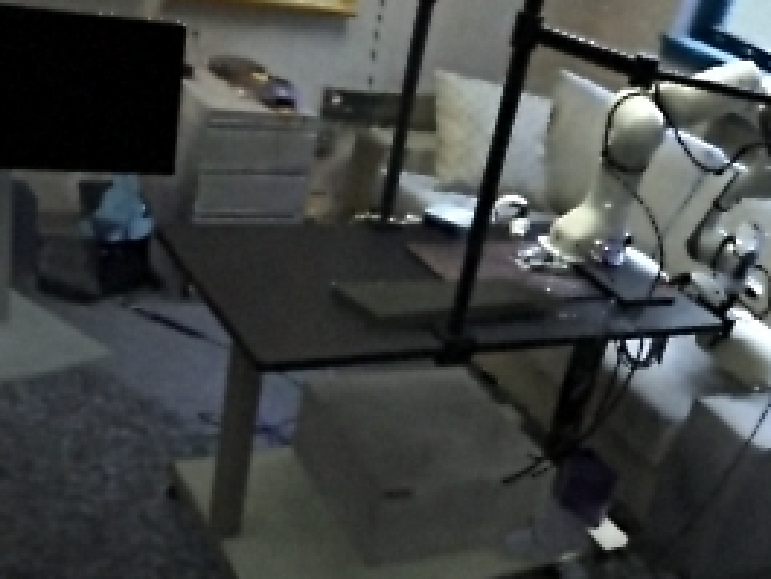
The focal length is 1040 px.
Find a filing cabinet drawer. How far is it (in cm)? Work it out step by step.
Location: (219, 149)
Endpoints: (204, 140), (313, 146)
Size in the image = √((313 - 204)² + (146 - 140)²) = 109 px
Physical size ≈ 36.3 cm
Distance from the camera = focal length × physical size / size in the image = 1040 × 36.3 / 109 = 346.3 cm
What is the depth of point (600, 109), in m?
3.96
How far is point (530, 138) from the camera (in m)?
3.96
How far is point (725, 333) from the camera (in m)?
2.79
